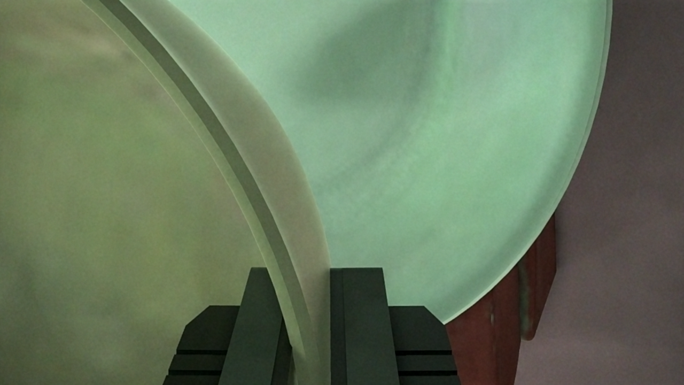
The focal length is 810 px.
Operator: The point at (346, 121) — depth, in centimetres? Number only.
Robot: 19.0
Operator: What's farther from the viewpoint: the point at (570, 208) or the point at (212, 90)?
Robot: point at (570, 208)
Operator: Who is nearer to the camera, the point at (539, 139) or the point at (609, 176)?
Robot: point at (539, 139)
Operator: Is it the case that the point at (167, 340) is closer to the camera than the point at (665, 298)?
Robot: yes
